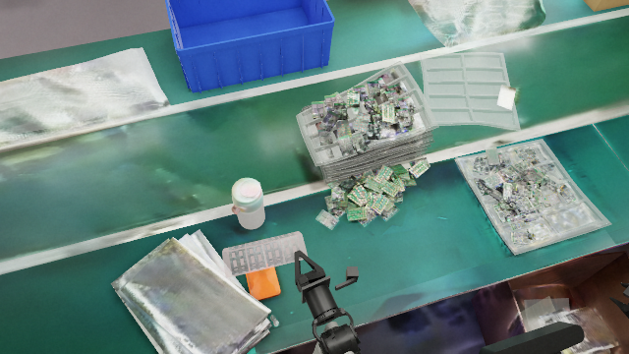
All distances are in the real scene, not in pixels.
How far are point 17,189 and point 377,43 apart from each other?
1430mm

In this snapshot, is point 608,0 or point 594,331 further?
point 608,0

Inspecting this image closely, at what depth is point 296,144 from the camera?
1651 millimetres

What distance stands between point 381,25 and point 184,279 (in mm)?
1333

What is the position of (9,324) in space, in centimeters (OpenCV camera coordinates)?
(-84.6, 40.7, 129.4)

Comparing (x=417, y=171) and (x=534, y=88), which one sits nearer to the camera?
(x=417, y=171)

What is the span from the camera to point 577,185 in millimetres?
1578

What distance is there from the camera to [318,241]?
144.7cm

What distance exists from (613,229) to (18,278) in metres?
1.829

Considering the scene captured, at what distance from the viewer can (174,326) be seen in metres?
1.253

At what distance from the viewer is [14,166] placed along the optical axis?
1.577 m

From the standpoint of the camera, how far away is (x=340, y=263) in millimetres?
1410

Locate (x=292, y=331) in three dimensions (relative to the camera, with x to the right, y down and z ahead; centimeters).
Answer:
(-6.1, 43.0, 129.7)

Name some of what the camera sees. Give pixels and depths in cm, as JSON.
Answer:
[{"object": "stacked tray", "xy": [367, 113], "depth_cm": 153.3}, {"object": "empty compartment tray", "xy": [476, 91], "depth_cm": 179.8}]

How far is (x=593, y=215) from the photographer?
1479 millimetres

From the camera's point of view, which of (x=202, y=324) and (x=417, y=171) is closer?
(x=202, y=324)

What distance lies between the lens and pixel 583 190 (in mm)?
1567

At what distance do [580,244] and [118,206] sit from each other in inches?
57.73
